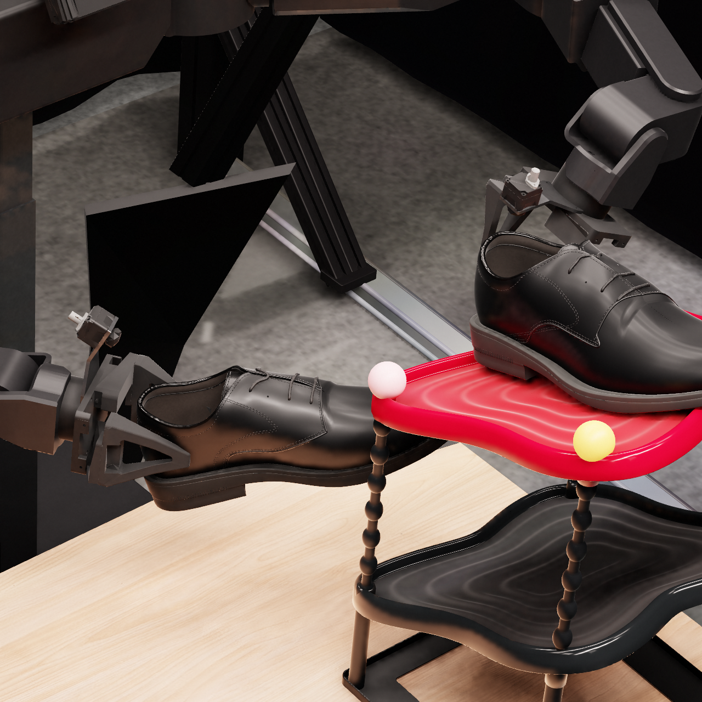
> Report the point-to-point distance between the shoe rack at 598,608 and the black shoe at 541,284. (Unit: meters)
0.27 meters
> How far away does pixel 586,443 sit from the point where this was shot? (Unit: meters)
2.02 meters
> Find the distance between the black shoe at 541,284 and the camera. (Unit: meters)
2.17 meters
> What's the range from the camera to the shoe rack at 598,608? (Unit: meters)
2.24 meters
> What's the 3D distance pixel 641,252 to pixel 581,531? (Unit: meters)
2.18 meters
